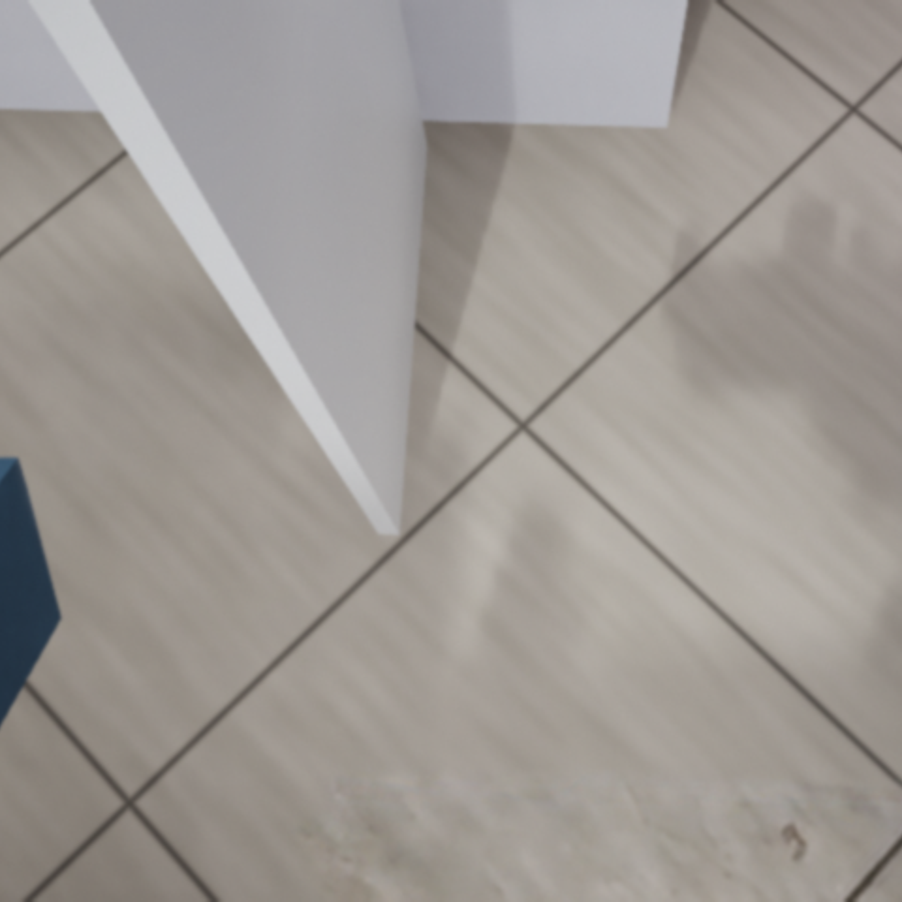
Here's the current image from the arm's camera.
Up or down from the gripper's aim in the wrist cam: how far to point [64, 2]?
up: 7 millimeters
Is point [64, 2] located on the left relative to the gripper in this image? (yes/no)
yes
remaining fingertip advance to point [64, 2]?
261 millimeters
